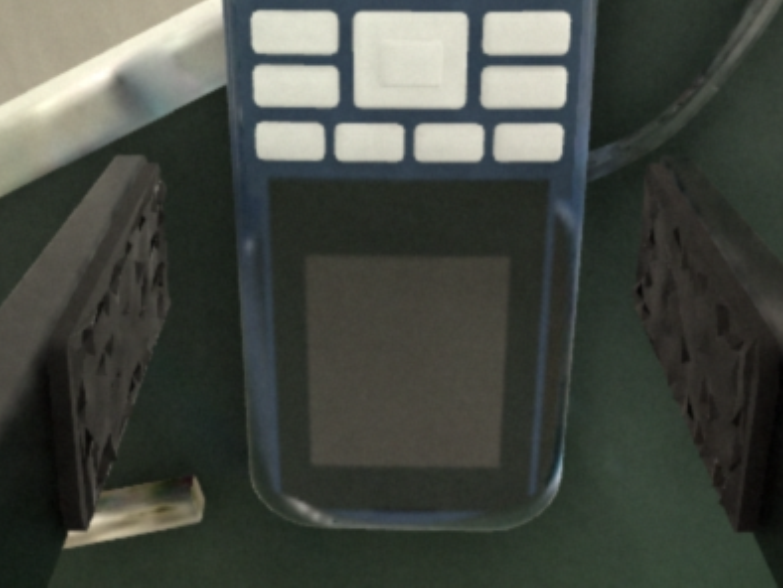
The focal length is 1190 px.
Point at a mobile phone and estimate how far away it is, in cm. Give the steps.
Pixel: (382, 330)
Endpoints: (231, 130), (588, 130)
Size in the image = 588 − 231 = 357 px
True size ≈ 4.9 cm
Depth = focal length × true size ÷ size in the image = 1190 × 4.9 ÷ 357 = 16.3 cm
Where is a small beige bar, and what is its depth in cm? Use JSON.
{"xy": [181, 505], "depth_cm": 20.3}
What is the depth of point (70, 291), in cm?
12.4
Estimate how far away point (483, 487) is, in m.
0.186
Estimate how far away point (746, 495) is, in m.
0.120
